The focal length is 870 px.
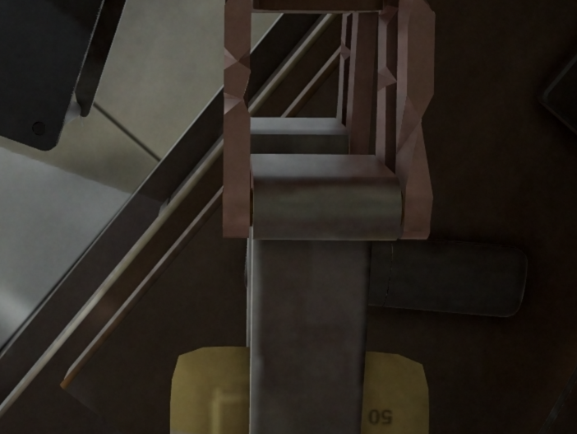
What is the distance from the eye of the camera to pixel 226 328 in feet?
1.479

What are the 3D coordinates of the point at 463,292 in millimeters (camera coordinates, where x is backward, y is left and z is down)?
(-434, -85, 37)

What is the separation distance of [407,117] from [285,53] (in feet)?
2.849

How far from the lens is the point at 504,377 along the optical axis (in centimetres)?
46.6

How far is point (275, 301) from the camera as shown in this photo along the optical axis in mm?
156

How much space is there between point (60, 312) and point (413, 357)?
26.34 inches

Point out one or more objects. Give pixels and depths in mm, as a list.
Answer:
- dark grey rounded bar (491, 288): 434 mm

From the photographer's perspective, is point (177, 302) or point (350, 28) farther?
point (177, 302)

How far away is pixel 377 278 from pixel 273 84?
17.5 centimetres

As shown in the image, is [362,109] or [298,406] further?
[362,109]

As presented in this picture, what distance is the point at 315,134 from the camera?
191 mm

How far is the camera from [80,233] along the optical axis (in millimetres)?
1141

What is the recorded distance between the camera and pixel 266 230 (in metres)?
0.131

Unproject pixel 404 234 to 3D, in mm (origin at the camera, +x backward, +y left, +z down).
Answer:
(-134, -17, 3)

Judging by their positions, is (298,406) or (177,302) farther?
(177,302)

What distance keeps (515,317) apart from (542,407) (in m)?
0.053

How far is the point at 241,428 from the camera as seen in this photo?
0.189m

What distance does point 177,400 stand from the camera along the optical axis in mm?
190
